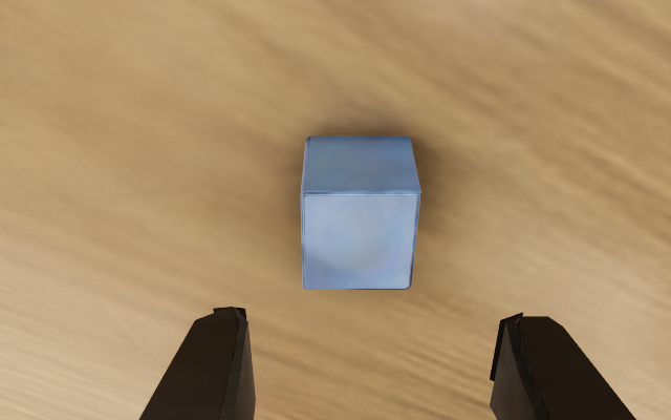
In this photo, of the spot at (539,194) and the blue cube seen at (340,237), the more distant one is the spot at (539,194).
Out of the spot at (139,190) and the spot at (661,370), the one further from the camera is the spot at (661,370).
The spot at (60,137) sits 17 cm from the camera.
In the real scene, the blue cube seen at (340,237) and the spot at (511,292) are separated by 8 cm, point to point.
The z-distance from the camera to the spot at (511,292) is 20 cm.
Looking through the camera, the spot at (392,151) is about 16 cm away.
The distance between the camera and the spot at (522,153) comes out to 18 cm.
A straight line from the spot at (522,153) to the spot at (392,151) would be 4 cm long.
